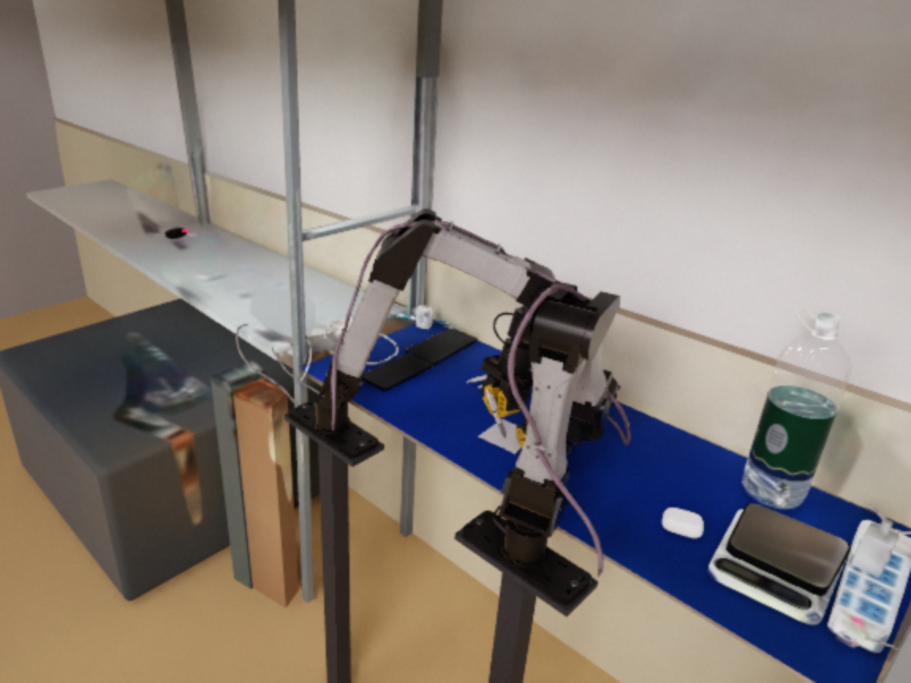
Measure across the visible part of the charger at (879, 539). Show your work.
Actual size ≈ 8.3 cm
Opposite edges: (864, 570), (889, 520)
Size in the image = √((889 − 864)² + (570 − 520)²) = 56 px
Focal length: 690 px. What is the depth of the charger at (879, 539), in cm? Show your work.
Depth = focal length × actual size / size in the image = 690 × 8.3 / 56 = 102.3 cm
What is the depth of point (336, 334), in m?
1.67
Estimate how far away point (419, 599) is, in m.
1.93
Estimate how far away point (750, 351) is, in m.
1.23
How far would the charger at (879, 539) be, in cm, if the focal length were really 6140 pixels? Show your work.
Depth = focal length × actual size / size in the image = 6140 × 8.3 / 56 = 910.0 cm
